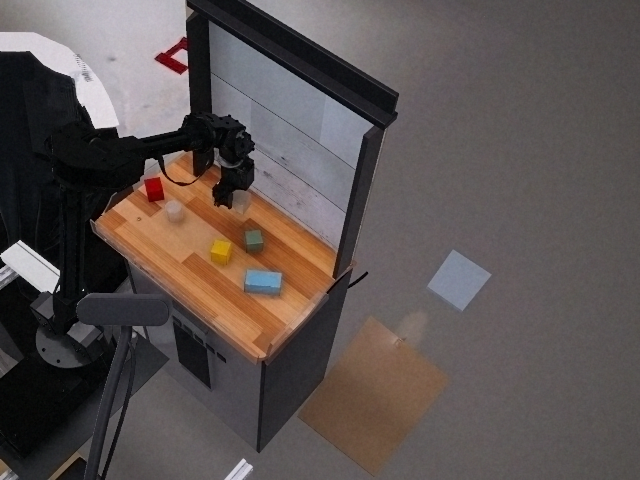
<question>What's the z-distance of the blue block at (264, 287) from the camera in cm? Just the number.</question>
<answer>106.4</answer>
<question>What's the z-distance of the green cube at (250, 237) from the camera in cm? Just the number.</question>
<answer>111.2</answer>
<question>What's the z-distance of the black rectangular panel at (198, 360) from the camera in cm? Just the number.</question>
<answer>125.7</answer>
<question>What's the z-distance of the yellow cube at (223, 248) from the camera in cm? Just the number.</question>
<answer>109.3</answer>
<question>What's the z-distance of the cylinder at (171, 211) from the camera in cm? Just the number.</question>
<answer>112.5</answer>
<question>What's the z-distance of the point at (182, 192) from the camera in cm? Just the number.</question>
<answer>118.9</answer>
